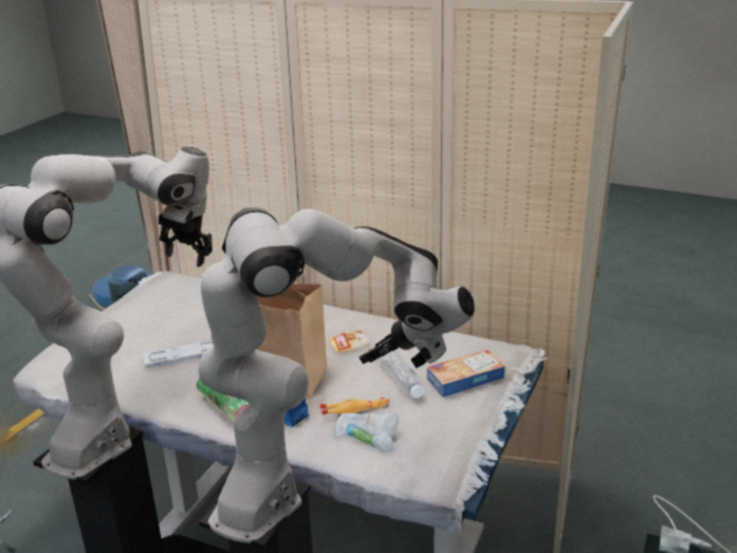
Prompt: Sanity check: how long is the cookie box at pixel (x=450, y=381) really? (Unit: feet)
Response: 0.7

